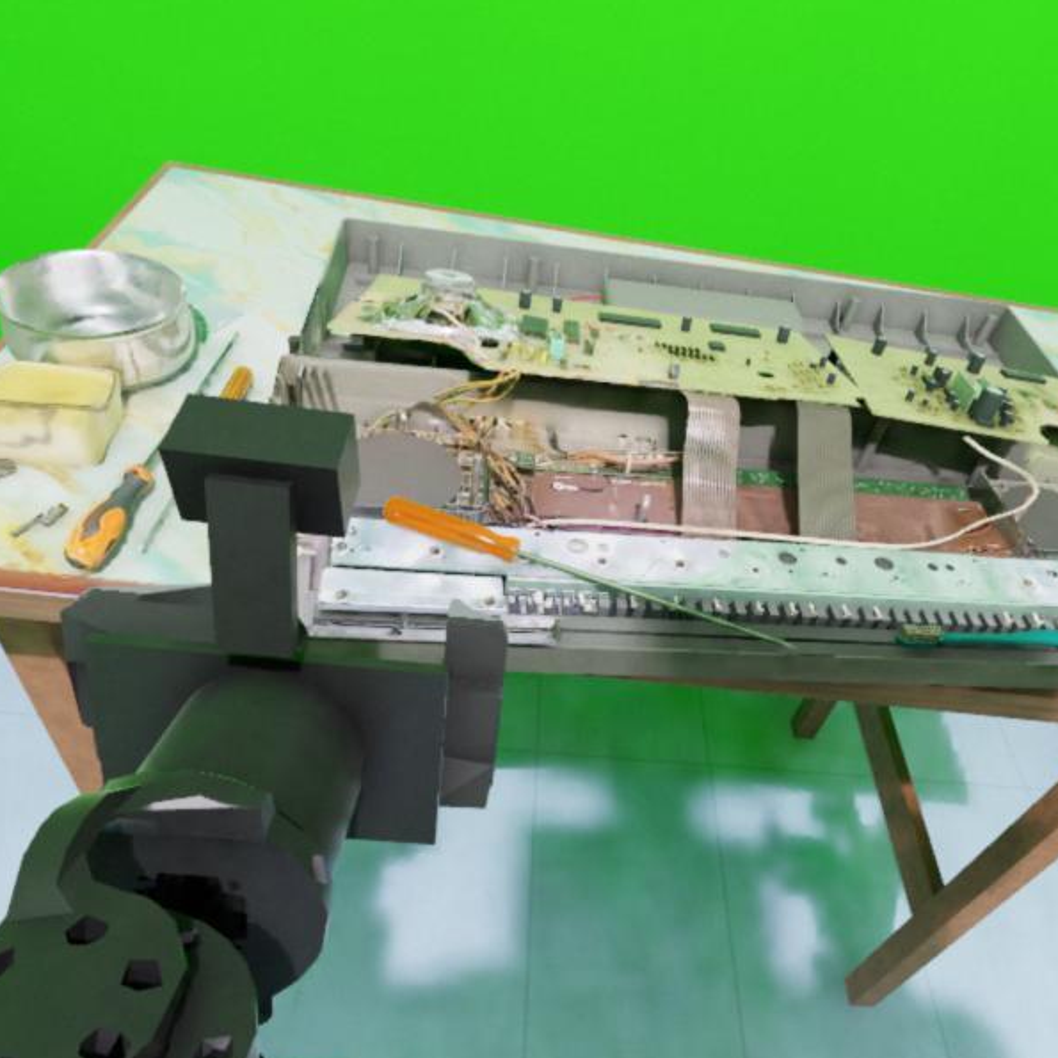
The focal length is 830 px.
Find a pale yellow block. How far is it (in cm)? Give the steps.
Position in the image: (34, 427)
Endpoints: (28, 461), (32, 362)
Size in pixels = sqrt((32 - 28)^2 + (461 - 362)^2) = 99 px
Actual size ≈ 6.9 cm
Distance from the camera = focal length * actual size / size in pixels = 830 * 6.9 / 99 = 57.8 cm
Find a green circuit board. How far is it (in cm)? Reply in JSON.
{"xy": [943, 384], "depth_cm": 69.2}
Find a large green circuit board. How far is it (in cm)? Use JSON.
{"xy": [712, 344], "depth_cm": 68.5}
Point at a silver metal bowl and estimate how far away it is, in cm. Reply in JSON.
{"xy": [137, 338], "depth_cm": 58.9}
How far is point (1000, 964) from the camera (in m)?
1.33
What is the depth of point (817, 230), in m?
1.13
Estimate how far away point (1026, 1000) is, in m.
1.30
